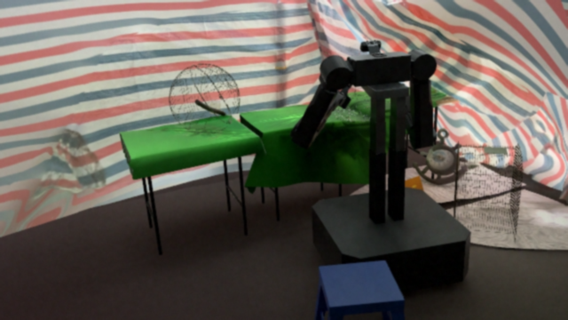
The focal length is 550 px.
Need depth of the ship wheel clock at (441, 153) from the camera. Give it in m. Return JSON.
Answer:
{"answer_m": 3.42}
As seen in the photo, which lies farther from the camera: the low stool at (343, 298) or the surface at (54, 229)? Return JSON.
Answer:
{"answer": "surface at (54, 229)"}
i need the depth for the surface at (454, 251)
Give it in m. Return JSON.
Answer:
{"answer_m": 2.41}
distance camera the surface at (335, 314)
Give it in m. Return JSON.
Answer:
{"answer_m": 1.93}
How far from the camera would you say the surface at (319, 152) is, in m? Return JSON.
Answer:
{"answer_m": 3.00}
